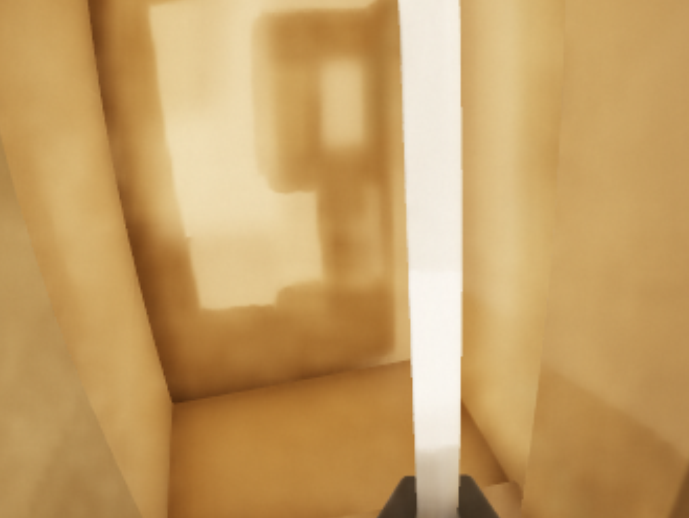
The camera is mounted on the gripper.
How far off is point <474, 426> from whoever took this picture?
17.3 centimetres

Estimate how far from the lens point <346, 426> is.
17.8 centimetres

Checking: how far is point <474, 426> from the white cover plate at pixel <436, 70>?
13.1 centimetres

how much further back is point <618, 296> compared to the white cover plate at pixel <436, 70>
2.2 centimetres

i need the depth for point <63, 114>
11.9 centimetres

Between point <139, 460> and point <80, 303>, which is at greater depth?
point <139, 460>

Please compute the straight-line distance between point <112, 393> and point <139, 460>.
2.1 centimetres

